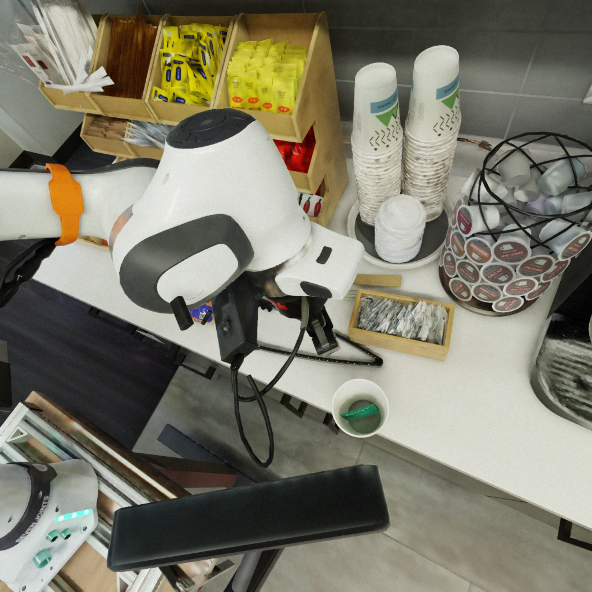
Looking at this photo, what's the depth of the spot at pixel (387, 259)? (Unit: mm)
768 mm.
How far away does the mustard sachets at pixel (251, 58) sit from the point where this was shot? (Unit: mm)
629 mm.
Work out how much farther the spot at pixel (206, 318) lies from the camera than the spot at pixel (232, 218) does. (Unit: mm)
132 mm.
